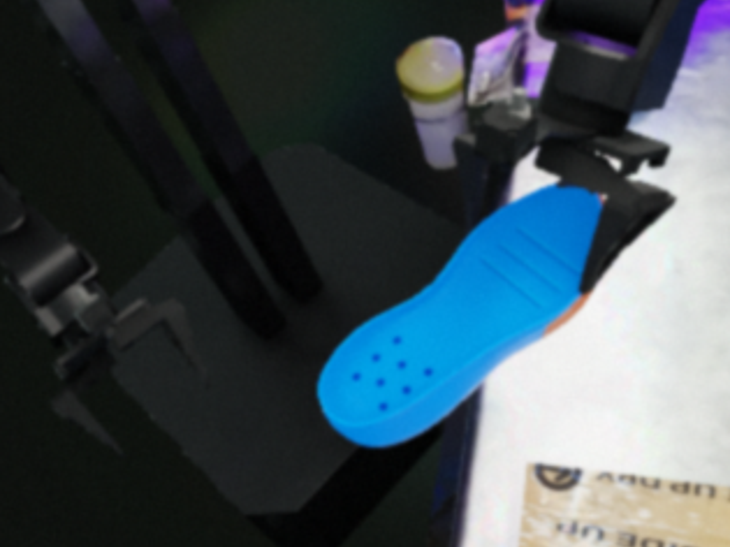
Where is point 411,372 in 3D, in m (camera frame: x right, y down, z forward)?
(0.030, 0.064, 0.544)

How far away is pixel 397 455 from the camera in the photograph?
4.579ft

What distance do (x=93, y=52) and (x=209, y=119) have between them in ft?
0.671

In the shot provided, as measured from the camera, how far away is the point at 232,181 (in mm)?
1191

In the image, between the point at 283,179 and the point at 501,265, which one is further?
the point at 283,179

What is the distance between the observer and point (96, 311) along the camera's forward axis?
0.665m

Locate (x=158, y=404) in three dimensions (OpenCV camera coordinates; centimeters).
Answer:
(-36.0, 22.9, 141.3)

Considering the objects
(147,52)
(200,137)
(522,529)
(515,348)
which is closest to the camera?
(515,348)

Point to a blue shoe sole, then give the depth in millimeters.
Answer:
(508, 256), 585 millimeters

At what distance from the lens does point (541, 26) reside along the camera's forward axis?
1.679 ft

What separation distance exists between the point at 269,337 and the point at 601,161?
99.3cm

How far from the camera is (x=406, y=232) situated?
1.492 metres

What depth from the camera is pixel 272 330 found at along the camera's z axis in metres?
1.425

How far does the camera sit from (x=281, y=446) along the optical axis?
131.1 cm

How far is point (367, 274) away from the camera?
1.461 m

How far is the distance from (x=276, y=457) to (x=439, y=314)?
0.806 meters

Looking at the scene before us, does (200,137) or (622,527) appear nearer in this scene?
(622,527)

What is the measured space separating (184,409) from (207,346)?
12.4 cm
